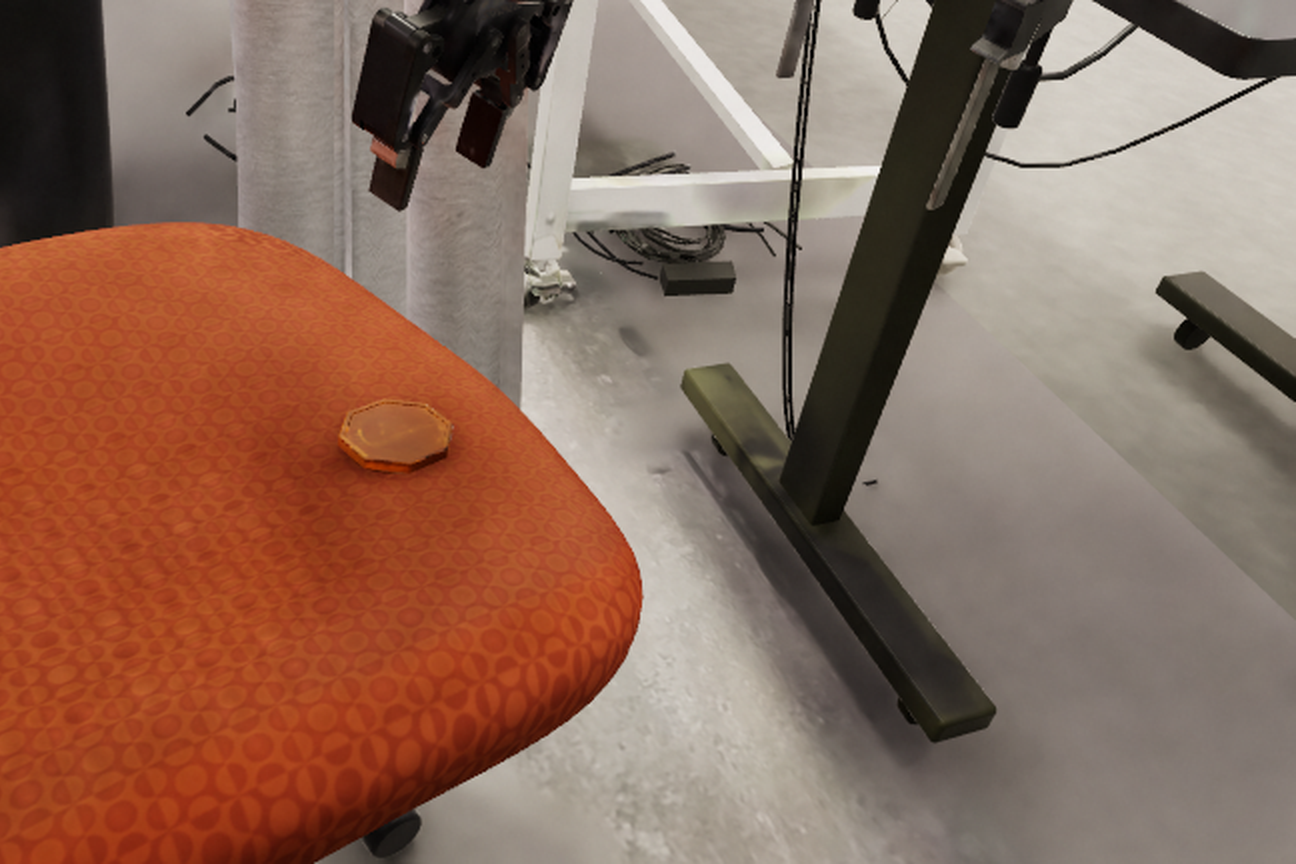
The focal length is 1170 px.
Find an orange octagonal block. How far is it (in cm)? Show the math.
Location: (401, 447)
Opposite edges: (342, 430), (449, 441)
Size in the image = √((449 − 342)² + (441 − 430)²) = 108 px
Physical size ≈ 6.4 cm
Distance = focal length × physical size / size in the image = 1170 × 6.4 / 108 = 69.3 cm
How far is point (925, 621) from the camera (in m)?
1.263
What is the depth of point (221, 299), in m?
0.779
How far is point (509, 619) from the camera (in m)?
0.578
